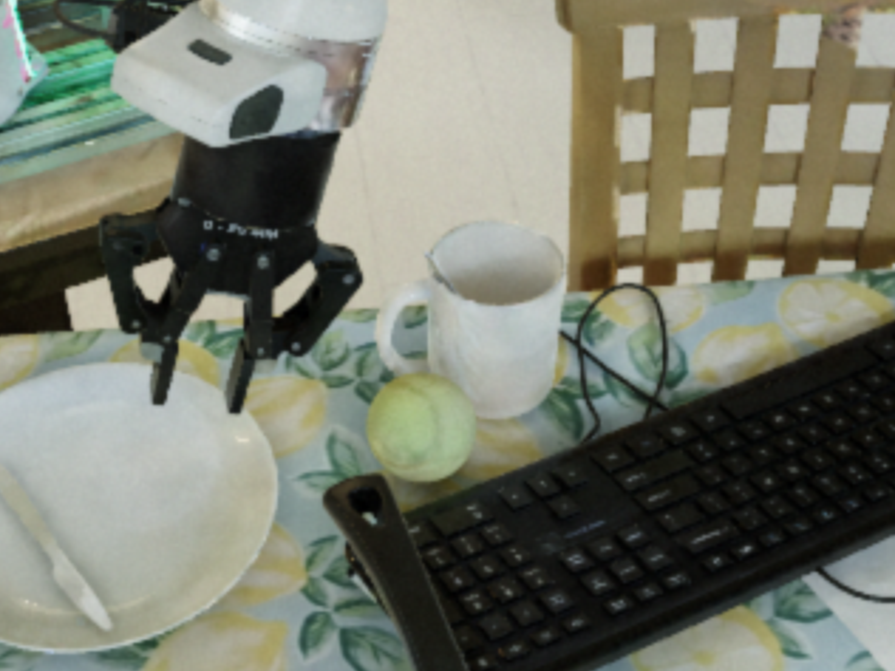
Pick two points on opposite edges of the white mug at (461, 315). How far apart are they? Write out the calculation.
Real size ≈ 11.1 cm
Opposite edges: (379, 306), (560, 326)
Size in pixels = sqrt((560 - 379)^2 + (326 - 306)^2) = 182 px
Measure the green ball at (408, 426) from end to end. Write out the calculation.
Real size ≈ 6.5 cm
Opposite edges: (365, 426), (475, 426)
Size in pixels = 475 - 365 = 110 px
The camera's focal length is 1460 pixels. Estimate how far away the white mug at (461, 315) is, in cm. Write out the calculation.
Depth = focal length * real size / size in pixels = 1460 * 11.1 / 182 = 89.0 cm
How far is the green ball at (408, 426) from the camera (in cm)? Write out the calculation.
Depth = focal length * real size / size in pixels = 1460 * 6.5 / 110 = 86.3 cm
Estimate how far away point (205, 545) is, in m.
0.850
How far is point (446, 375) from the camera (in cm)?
91.5
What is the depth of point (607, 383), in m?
0.943
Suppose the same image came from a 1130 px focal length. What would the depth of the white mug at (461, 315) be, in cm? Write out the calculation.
Depth = focal length * real size / size in pixels = 1130 * 11.1 / 182 = 68.9 cm
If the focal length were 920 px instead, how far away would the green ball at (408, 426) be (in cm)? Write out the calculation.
Depth = focal length * real size / size in pixels = 920 * 6.5 / 110 = 54.4 cm
